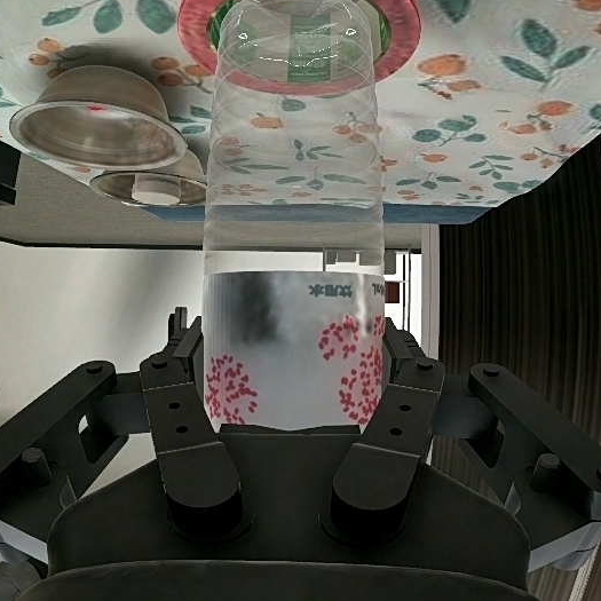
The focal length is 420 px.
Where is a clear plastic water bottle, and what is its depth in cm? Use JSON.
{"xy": [309, 299], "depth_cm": 11.7}
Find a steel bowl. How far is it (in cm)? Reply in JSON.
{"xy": [62, 111], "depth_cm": 29.1}
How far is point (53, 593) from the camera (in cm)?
2.4
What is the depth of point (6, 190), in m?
0.548
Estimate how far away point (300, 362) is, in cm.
11.4
